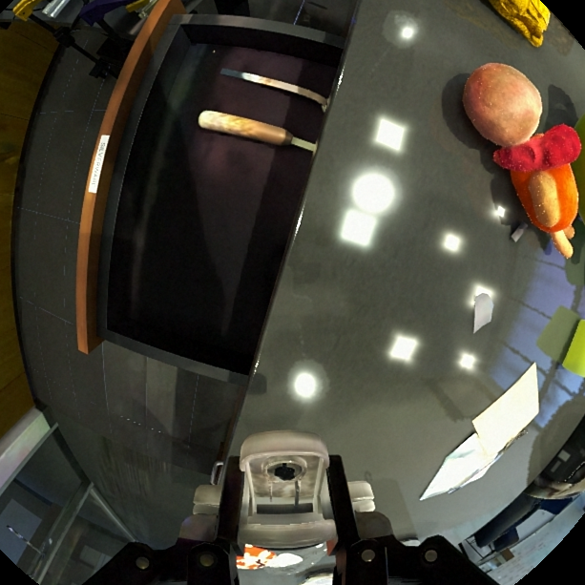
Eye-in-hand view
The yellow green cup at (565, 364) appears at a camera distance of 264 mm.
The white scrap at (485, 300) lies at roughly 231 mm from the camera.
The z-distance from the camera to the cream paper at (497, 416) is 294 mm.
